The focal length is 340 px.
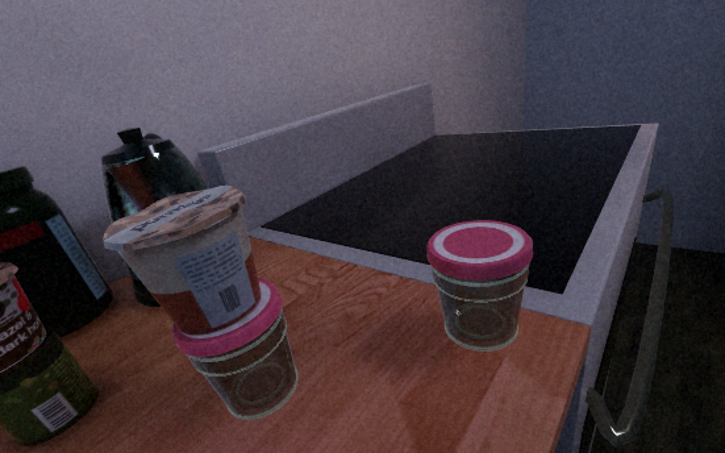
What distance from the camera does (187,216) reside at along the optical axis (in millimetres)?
212

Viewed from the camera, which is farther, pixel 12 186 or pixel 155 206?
pixel 12 186

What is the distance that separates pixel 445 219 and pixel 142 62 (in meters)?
0.553

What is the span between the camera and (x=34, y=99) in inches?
18.71

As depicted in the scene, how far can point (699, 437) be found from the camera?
979 millimetres

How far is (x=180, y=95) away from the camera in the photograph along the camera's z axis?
61.8cm

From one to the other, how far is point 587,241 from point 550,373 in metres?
0.222

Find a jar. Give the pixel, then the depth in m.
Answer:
(495, 283), 0.249 m

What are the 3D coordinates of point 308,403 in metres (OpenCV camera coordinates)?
(-0.045, 0.148, 0.271)

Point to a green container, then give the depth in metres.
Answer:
[50,410], 0.280 metres

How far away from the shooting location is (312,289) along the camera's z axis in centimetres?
43.0

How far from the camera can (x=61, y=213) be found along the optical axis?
44.3cm

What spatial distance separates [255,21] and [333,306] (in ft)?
2.049

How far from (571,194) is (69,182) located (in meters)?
0.765

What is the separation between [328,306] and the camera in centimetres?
39.0

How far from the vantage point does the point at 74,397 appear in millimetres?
296

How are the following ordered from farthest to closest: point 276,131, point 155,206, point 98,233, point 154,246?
point 276,131 → point 98,233 → point 155,206 → point 154,246

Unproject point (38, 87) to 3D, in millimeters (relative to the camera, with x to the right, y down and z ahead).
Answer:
(-447, -189, 478)

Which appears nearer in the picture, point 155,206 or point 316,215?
point 155,206
